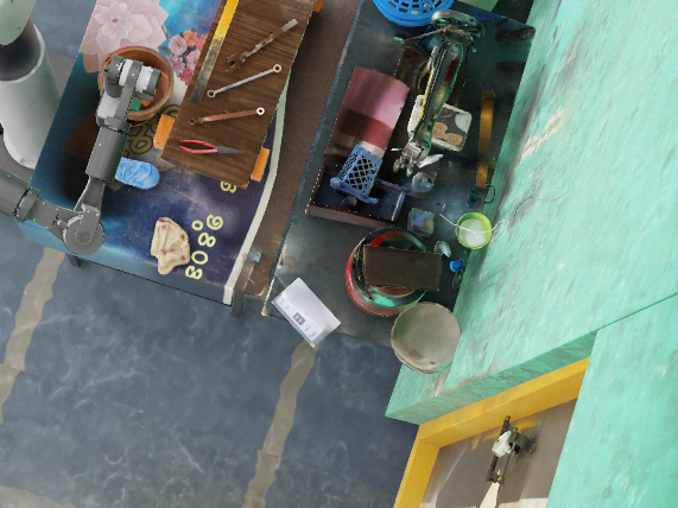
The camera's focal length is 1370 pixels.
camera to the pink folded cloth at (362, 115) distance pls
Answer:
around 3.44 meters
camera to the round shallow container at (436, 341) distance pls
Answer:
around 3.40 meters
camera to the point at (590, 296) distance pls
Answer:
around 2.25 meters
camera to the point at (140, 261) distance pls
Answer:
around 3.37 meters
